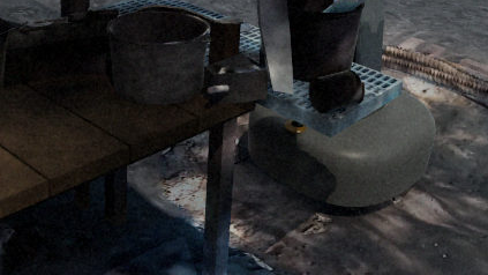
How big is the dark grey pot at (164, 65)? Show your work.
Actual size: about 20.1 cm
Opposite edges: (110, 57), (205, 57)
Size in the image = 205 - 110 = 95 px
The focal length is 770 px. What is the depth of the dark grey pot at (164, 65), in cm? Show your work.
Depth = focal length * actual size / size in the image = 770 * 20.1 / 95 = 162.9 cm
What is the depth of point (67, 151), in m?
1.437
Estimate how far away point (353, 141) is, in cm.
231.7
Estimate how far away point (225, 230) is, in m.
1.902
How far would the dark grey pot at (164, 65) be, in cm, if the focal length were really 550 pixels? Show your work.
Depth = focal length * actual size / size in the image = 550 * 20.1 / 95 = 116.4 cm
